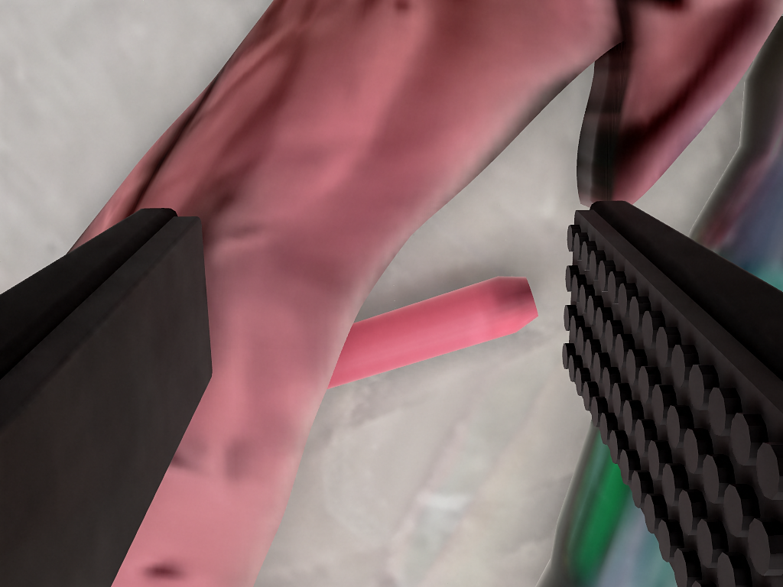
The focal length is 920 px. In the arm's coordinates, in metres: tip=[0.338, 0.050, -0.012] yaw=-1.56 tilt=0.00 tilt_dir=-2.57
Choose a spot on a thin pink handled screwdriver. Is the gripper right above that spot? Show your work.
Thin pink handled screwdriver: at (472, 322)
Going straight down, the gripper lands at: (384, 267)
Error right in the picture ≈ 0.014 m
Error up in the picture ≈ -0.015 m
Picture right, in the arm's axes = (cos(yaw), sin(yaw)) = (cos(-1.56), sin(-1.56)) = (0.011, -1.000)
Picture up, in the arm's axes = (-sin(yaw), cos(yaw)) = (1.000, 0.011)
Move = error right × picture right + error up × picture up = 0.014 × (0.011, -1.000) + (-0.015) × (1.000, 0.011) = (-0.015, -0.014) m
Target = tip + move = (0.338, 0.050) + (-0.015, -0.014) = (0.323, 0.036) m
Length of the move = √((-0.015)² + (-0.014)²) = 0.021 m
Lined up (within 0.02 m)? 0.021 ≥ 0.02, so no
